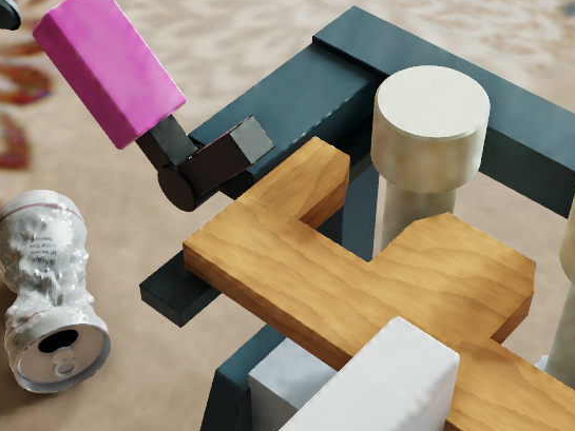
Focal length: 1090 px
**Question:** So how far away from us is the grey crushed can at [42, 326] in this picture in centimeters?
**Answer:** 55.6

**Question:** Work out how far the off-white cylinder at [433, 160] is from the grey crushed can at [42, 326]. Give it in centimeters.
**Answer:** 37.2

**Question:** quick q: point [144, 287] farther from cam than point [429, 389]?
**Answer:** yes

**Question:** From this vantage point, how far off is the off-white cylinder at [433, 160] in centimeters?
**Answer:** 22.5

**Question:** What's the distance to point [484, 292] from the camera position in centimeters?
**Answer:** 21.5

**Question:** Say the depth of point [44, 270]. Give it in centimeters.
**Answer:** 60.3

